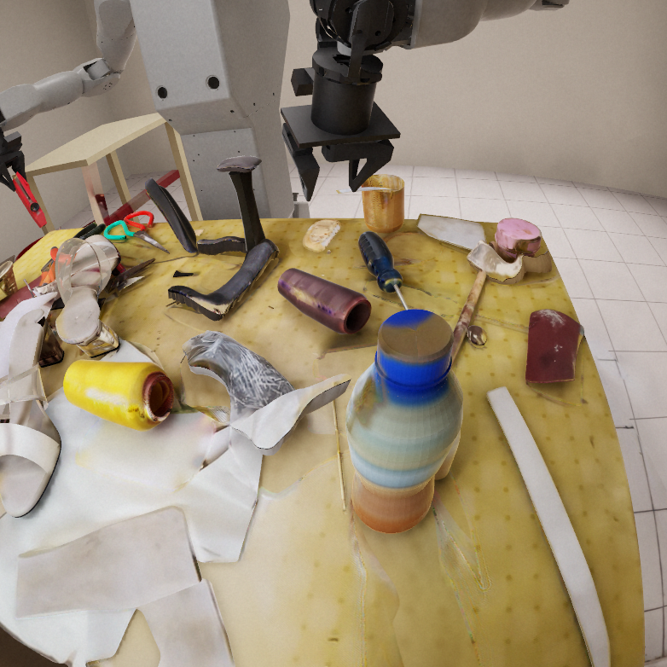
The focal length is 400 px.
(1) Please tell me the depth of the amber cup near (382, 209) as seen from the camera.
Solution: 56.5 centimeters
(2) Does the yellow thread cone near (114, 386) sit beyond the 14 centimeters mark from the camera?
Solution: Yep
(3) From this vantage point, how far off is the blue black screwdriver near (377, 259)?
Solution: 50.3 centimeters
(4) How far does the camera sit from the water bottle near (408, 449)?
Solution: 18.8 centimeters
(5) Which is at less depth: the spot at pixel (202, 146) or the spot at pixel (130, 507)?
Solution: The spot at pixel (130, 507)
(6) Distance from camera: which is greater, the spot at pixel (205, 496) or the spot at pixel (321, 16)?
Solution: The spot at pixel (205, 496)
